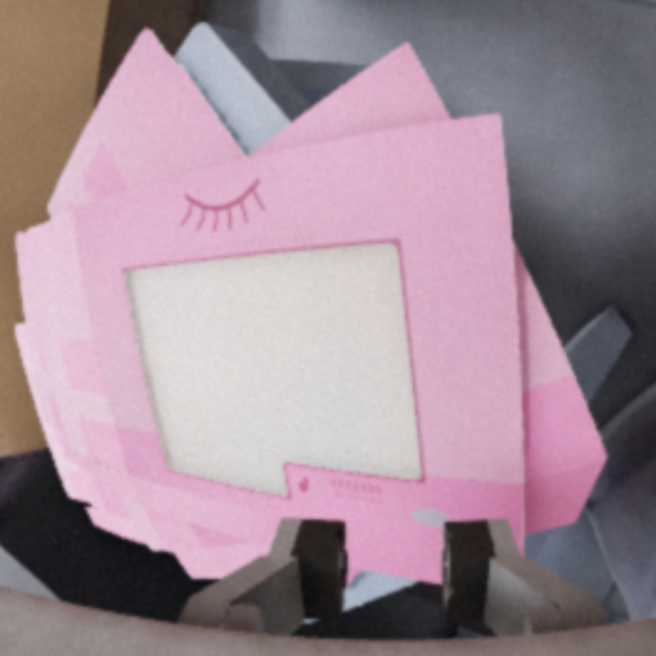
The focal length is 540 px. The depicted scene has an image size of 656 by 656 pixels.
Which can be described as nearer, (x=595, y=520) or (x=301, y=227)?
(x=301, y=227)

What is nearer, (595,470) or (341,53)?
(595,470)

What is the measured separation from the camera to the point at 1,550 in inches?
14.98

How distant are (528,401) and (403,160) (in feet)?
0.307

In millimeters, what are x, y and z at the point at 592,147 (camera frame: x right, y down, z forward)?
(217, -152, 392)

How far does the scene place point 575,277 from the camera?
1.401 ft

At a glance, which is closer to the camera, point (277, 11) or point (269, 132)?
point (269, 132)

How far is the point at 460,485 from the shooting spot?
0.192m

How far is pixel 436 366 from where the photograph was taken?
0.609 feet

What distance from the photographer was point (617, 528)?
358 millimetres

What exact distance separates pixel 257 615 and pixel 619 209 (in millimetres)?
427

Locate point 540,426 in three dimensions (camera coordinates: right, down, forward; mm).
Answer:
(74, 35, 176)

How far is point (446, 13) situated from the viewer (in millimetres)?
425

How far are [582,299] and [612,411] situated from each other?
108 mm

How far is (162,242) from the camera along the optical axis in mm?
243

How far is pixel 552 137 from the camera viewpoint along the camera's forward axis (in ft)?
1.337

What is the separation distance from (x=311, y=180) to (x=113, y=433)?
0.210 metres

